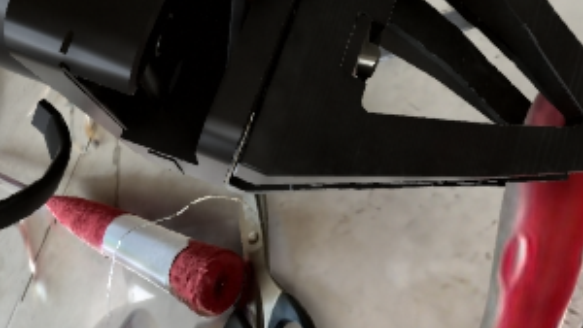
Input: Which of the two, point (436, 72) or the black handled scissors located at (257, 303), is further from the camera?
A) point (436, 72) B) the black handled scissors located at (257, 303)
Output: B
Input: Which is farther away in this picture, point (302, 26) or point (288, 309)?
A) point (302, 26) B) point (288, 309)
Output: B
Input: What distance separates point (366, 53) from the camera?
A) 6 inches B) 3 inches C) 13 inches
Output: B
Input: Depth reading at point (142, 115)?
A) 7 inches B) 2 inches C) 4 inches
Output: C
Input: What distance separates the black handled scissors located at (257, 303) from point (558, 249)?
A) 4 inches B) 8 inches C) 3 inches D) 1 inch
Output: B
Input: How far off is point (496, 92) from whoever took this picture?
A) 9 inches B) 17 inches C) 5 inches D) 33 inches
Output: C
